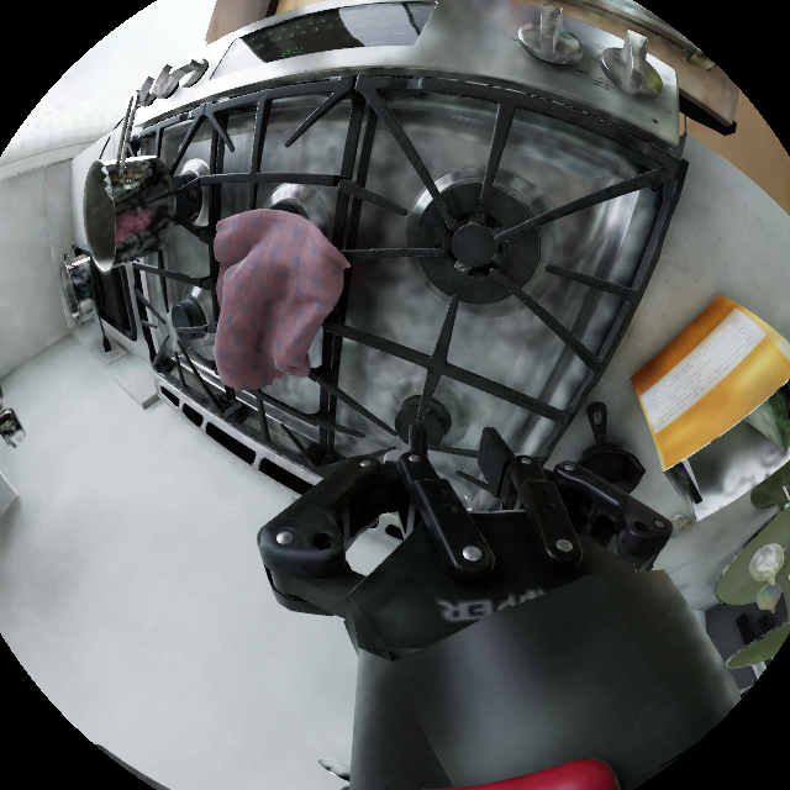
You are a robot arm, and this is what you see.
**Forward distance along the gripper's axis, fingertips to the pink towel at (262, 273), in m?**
0.164 m

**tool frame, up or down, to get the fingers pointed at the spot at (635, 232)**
up

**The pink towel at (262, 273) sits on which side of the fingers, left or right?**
left

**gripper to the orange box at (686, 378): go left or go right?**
right

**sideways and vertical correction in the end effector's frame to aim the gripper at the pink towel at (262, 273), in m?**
left: 0.167 m / up: 0.111 m

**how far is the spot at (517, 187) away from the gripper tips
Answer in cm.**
24.5 cm

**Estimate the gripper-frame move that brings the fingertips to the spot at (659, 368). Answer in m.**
right: 0.217 m / up: 0.034 m / forward: 0.065 m

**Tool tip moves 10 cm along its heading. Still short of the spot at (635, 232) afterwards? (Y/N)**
N

